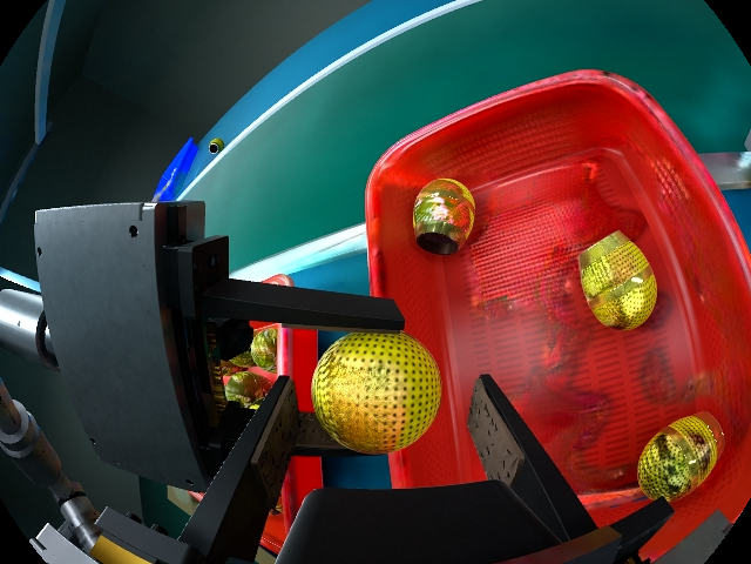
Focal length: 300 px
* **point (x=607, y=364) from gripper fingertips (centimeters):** 18
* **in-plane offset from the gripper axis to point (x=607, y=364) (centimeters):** 17 to the right; 3 down
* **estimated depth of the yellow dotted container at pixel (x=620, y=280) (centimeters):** 14
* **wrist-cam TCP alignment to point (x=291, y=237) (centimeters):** 13 to the left; 3 up
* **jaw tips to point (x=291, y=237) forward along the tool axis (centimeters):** 35
